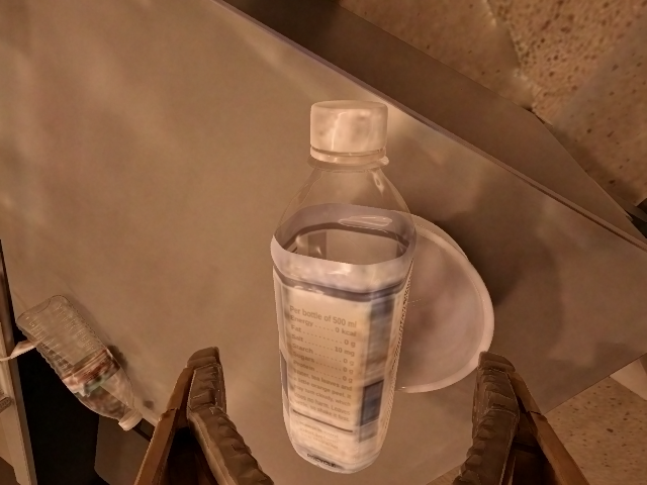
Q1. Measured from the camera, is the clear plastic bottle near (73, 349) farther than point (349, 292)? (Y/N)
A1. Y

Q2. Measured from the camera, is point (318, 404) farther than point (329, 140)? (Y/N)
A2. Y

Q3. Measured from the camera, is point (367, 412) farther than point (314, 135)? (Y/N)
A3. Y

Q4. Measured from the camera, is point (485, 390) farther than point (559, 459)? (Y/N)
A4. Y

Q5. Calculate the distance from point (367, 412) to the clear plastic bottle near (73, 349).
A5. 0.460 meters

